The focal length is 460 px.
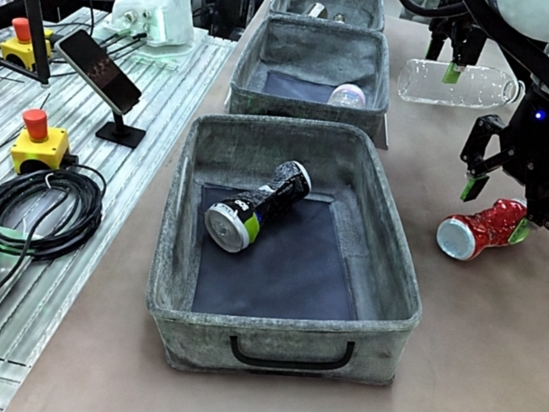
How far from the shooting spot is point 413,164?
700 millimetres

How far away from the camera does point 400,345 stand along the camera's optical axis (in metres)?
0.383

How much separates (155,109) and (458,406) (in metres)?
0.785

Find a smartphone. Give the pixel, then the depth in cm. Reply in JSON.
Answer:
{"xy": [114, 88], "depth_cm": 81.1}

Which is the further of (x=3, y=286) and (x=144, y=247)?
(x=3, y=286)

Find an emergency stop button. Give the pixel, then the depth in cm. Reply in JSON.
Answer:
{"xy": [53, 153], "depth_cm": 72.6}

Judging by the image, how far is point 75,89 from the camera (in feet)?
3.193

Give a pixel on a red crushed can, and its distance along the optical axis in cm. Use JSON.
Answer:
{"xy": [482, 234], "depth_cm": 52.5}

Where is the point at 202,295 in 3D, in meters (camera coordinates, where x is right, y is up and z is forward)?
(-0.071, -0.088, 0.457)

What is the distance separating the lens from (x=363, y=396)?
41.1 centimetres

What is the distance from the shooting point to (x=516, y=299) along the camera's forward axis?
0.527 metres

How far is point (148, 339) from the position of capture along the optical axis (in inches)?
16.39

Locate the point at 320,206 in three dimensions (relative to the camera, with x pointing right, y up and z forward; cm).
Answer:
(5.8, 0.0, 58.7)

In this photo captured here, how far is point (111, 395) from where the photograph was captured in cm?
37.6

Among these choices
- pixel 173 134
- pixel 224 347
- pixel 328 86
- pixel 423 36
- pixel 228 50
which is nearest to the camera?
pixel 224 347

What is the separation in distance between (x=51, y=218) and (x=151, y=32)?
23.22 inches

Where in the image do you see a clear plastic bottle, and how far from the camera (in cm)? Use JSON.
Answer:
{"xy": [475, 86], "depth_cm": 82.0}

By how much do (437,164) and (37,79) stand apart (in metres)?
0.710

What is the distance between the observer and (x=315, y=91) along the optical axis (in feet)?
2.693

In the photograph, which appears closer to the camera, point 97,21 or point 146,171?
point 146,171

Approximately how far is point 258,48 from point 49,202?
1.404 ft

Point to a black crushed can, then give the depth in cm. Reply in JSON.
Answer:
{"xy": [267, 202], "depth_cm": 50.4}
